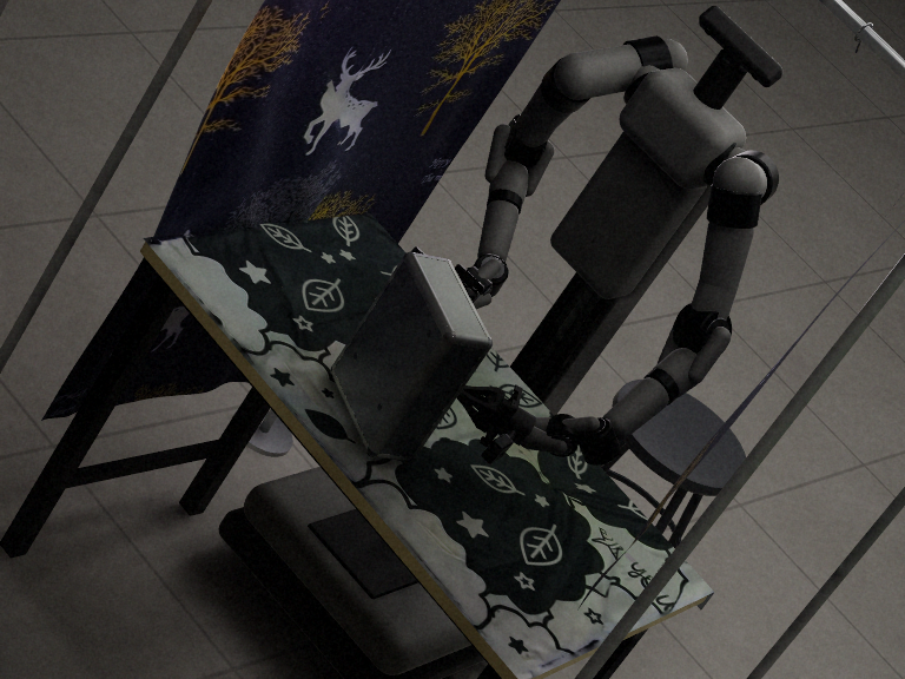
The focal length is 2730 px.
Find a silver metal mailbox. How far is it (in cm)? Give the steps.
Pixel: (428, 368)
Endpoints: (359, 434), (460, 281)
Span in pixels = √((460 - 359)² + (434 - 281)²) = 183 px
True span ≈ 30.7 cm
Distance = focal length × true span / span in pixels = 2730 × 30.7 / 183 = 458.0 cm
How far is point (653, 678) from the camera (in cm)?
582.3
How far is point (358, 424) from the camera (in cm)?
456.4
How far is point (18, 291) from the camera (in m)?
5.702
